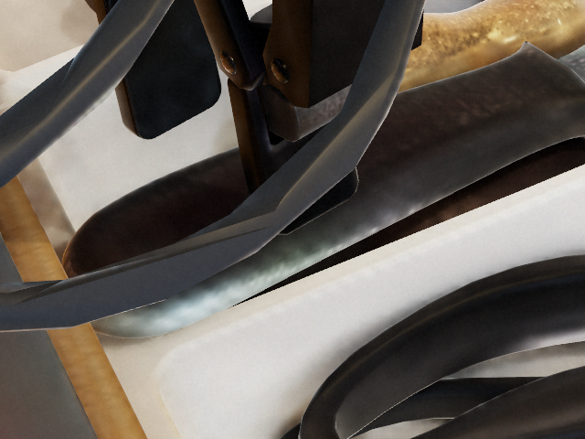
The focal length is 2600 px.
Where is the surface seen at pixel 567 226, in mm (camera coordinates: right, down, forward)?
(59, 1, 554)

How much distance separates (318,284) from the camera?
0.540 metres

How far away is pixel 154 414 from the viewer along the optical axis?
0.522 metres

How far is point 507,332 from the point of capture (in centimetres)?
55.9

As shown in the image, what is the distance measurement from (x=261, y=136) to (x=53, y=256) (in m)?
0.047

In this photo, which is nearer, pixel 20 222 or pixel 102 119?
pixel 20 222

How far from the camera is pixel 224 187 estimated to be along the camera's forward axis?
543 millimetres

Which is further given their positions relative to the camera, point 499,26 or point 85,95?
point 499,26

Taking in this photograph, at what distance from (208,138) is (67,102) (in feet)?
1.214

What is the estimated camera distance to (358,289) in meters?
0.543

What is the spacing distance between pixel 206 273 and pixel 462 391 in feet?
0.977

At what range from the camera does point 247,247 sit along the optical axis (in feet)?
0.885

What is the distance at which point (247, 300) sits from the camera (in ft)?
1.862

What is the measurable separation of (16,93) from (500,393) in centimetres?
13.2

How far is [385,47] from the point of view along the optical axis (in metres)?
0.286

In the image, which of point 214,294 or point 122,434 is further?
point 214,294

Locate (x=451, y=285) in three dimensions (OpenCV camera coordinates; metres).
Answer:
(0.034, 0.014, 0.552)
